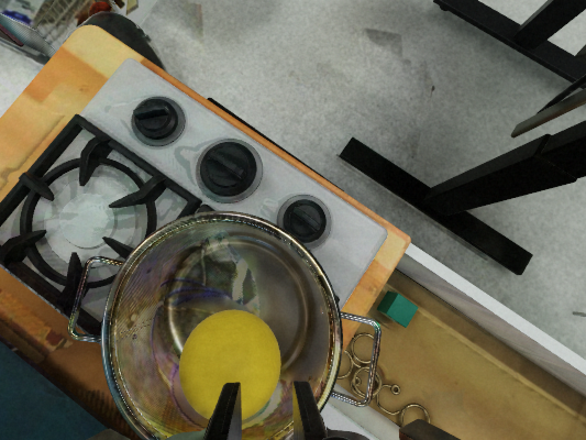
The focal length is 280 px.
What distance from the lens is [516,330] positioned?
27.5 centimetres

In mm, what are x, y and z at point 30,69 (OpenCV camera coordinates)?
(-852, -485, 834)

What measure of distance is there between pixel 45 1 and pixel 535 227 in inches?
60.66

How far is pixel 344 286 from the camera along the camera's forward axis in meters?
0.237

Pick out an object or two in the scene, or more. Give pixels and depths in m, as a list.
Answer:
- metal rings [360, 367]: 0.327 m
- stove knob [162, 124]: 0.231 m
- green block [393, 306]: 0.315 m
- yellow ball [224, 361]: 0.143 m

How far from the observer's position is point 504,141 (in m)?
0.921

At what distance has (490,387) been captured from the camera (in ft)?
1.124

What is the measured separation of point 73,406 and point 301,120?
0.848 metres

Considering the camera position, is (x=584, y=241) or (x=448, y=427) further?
(x=584, y=241)

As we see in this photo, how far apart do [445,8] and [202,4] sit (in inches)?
30.77

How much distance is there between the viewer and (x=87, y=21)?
740 mm

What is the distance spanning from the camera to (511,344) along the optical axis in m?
0.337

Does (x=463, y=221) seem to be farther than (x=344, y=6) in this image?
No

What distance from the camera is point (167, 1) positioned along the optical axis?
0.903 meters

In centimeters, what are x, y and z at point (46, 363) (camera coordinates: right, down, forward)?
(-21.1, 12.2, 22.1)

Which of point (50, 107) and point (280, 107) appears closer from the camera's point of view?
point (50, 107)

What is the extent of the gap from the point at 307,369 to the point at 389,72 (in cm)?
98.9

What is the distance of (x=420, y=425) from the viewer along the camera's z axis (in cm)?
7.0
